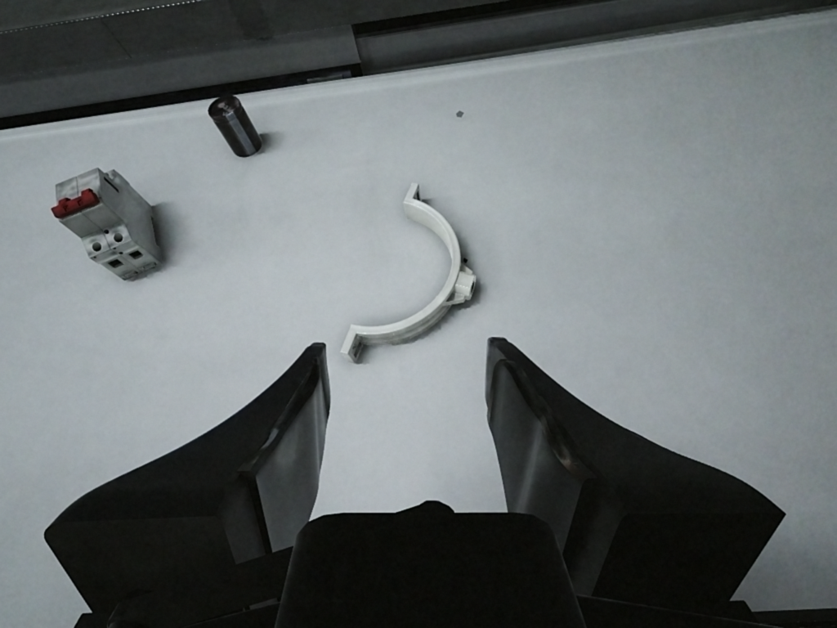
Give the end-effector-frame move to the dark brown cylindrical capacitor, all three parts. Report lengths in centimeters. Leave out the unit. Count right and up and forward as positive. (-14.8, +4.5, +31.0)
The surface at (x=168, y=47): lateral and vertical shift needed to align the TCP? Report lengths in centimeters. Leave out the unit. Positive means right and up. (-21.5, +10.4)
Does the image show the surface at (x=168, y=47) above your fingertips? yes
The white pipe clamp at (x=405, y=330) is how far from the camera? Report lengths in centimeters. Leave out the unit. 29.7
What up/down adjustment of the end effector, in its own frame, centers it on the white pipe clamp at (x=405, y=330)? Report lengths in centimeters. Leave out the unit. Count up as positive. -7.7
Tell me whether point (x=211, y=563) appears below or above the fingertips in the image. below
